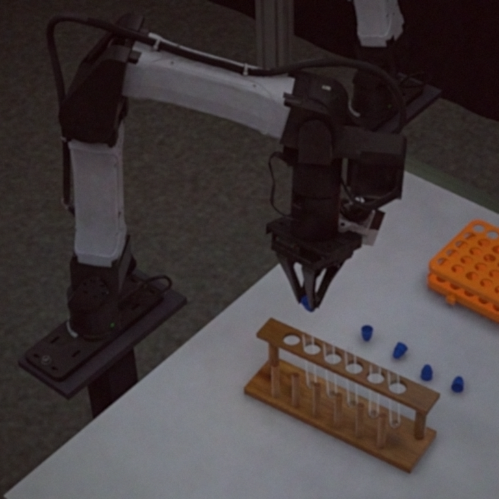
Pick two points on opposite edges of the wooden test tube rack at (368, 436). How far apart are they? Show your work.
True size ≈ 23.4 cm
Edges: (266, 361), (435, 438)
Size in pixels = √((435 − 266)² + (438 − 361)²) = 186 px
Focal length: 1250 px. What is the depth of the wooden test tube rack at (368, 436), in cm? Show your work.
Depth = focal length × true size / size in pixels = 1250 × 23.4 / 186 = 157.3 cm
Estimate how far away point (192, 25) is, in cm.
334.2
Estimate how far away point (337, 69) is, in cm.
316.4
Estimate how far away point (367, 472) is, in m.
1.489
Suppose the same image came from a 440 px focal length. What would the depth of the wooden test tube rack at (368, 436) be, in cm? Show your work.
Depth = focal length × true size / size in pixels = 440 × 23.4 / 186 = 55.4 cm
